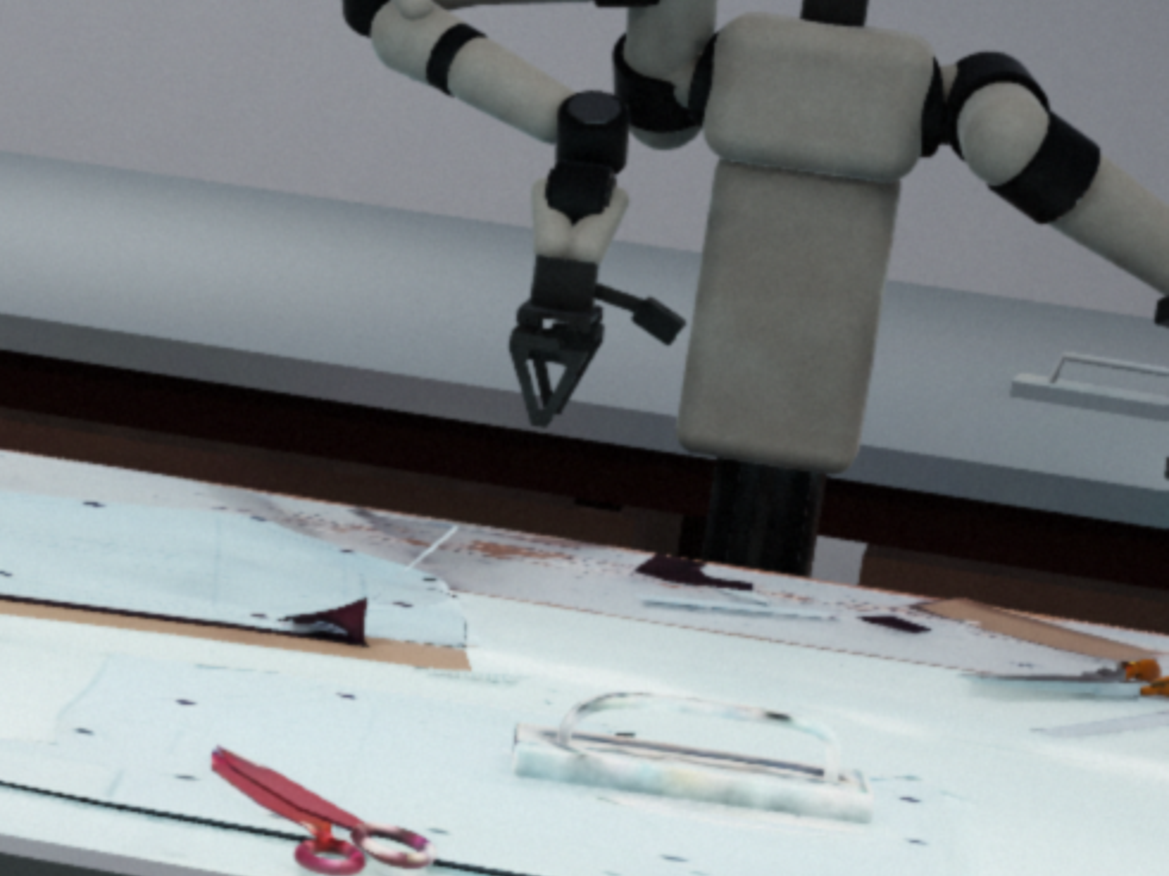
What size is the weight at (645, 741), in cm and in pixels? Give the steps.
Physical size ~ 25.6 cm
Opposite edges: (517, 724), (866, 773)
Size in pixels = sqrt((866 - 517)**2 + (773 - 724)**2) = 352 px
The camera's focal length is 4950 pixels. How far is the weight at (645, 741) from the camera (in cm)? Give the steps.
Depth = focal length * physical size / size in pixels = 4950 * 25.6 / 352 = 360.0 cm
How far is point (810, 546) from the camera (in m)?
4.781
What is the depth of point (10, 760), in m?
3.441
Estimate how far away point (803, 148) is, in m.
4.547
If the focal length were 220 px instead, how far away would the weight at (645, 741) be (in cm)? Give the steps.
Depth = focal length * physical size / size in pixels = 220 * 25.6 / 352 = 16.0 cm
